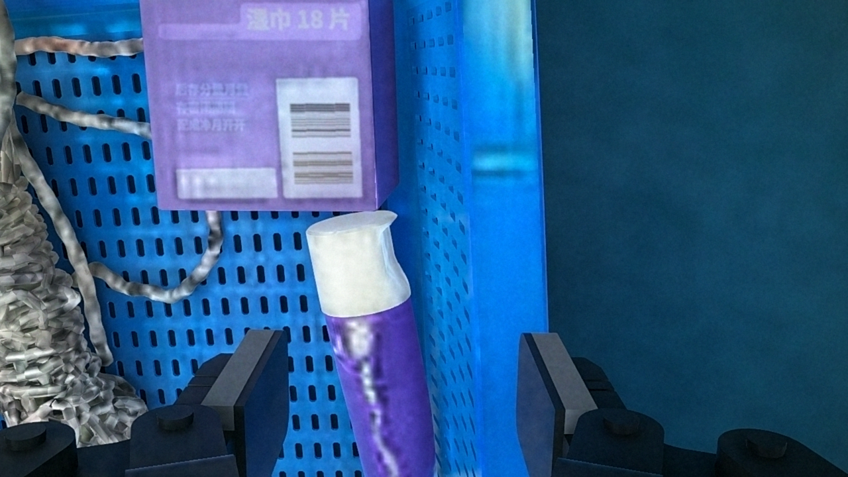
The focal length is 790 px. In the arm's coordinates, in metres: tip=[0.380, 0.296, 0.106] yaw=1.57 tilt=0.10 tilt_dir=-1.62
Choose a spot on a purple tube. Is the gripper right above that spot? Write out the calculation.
Purple tube: at (397, 443)
Where the gripper would land: (438, 260)
Error right in the picture ≈ -0.013 m
Error up in the picture ≈ -0.064 m
Picture right, in the arm's axes = (cos(yaw), sin(yaw)) = (cos(1.57), sin(1.57)) = (0.001, 1.000)
Picture up, in the arm's axes = (-sin(yaw), cos(yaw)) = (-1.000, 0.001)
Move = error right × picture right + error up × picture up = -0.013 × (0.001, 1.000) + (-0.064) × (-1.000, 0.001) = (0.064, -0.013) m
Goal = tip + move = (0.380, 0.296) + (0.064, -0.013) = (0.444, 0.283) m
Length of the move = √(0.064² + (-0.013)²) = 0.065 m
Lined up (within 0.02 m)? 0.065 ≥ 0.02, so no
